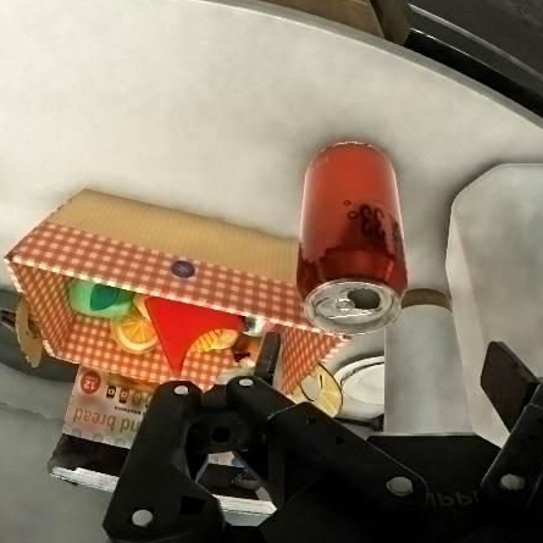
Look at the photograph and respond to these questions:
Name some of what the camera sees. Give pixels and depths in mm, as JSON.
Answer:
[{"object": "red soda can", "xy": [352, 233], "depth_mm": 211}]

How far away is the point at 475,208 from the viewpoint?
260 millimetres

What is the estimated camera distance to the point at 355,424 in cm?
71.1

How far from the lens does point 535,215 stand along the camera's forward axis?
21.8 centimetres

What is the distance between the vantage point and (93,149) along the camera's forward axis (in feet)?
0.97

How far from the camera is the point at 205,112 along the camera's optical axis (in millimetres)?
266

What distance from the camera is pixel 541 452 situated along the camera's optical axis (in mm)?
72

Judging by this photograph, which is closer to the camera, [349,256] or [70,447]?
[349,256]

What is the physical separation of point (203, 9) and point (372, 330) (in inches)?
8.63

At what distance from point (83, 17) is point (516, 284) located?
0.31 meters

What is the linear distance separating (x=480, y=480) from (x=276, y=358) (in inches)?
3.02

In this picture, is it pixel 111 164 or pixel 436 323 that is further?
pixel 436 323

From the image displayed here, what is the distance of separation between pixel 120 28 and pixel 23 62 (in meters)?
0.08

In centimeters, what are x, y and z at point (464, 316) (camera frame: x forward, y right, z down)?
(27.3, 14.1, 3.1)

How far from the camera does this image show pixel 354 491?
71mm

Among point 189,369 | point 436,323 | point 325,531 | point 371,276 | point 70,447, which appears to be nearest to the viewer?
point 325,531

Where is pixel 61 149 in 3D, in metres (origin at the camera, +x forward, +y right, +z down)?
(0.295, -0.172, -0.103)

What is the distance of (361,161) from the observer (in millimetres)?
249
